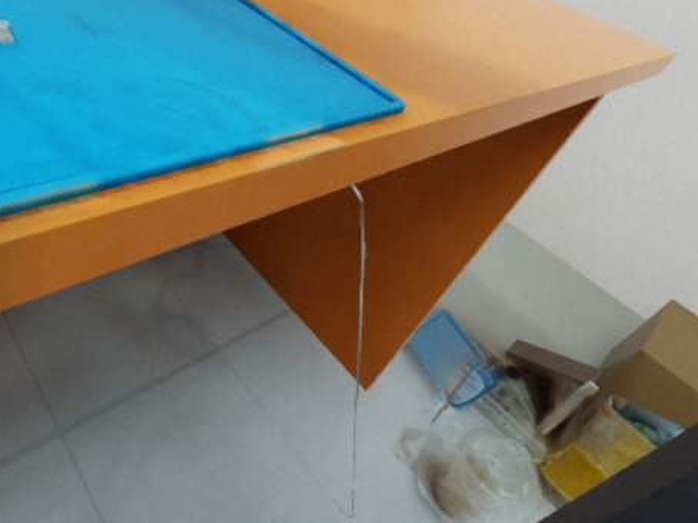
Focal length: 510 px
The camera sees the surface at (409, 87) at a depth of 26.6 cm.
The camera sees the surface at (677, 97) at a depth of 140.0 cm.
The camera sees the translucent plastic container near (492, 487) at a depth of 90.7 cm.
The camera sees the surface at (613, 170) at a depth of 153.2 cm.
